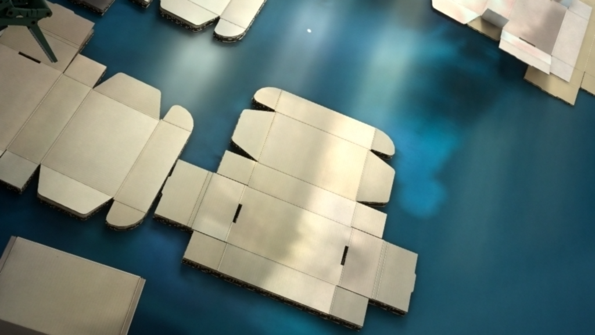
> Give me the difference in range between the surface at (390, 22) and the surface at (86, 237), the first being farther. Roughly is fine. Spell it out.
forty-seven centimetres
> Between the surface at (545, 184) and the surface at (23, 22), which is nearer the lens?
the surface at (23, 22)
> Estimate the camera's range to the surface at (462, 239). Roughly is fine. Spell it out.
one hundred forty-six centimetres
